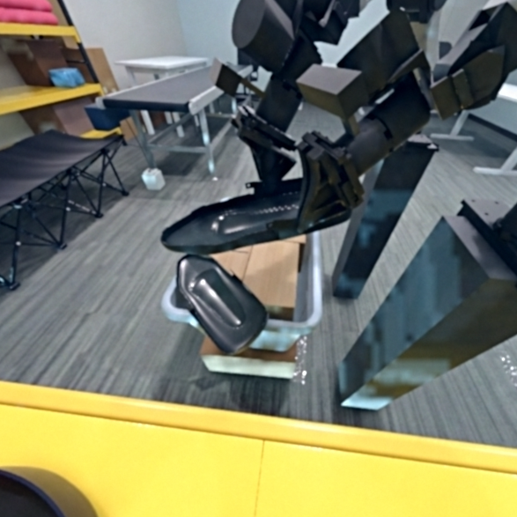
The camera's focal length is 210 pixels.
Edge to edge, how wide is the black housing seen at (200, 282), in millimetres? Reply in plain English.
The breadth of the black housing seen at (200, 282) is about 145 millimeters.

If you measured from the camera, would the black housing seen at (200, 282) or the conveyor seen at (171, 99) be closer? Reply in plain English.
In the depth comparison of the black housing seen at (200, 282) and the conveyor seen at (171, 99), the closer one is the black housing.

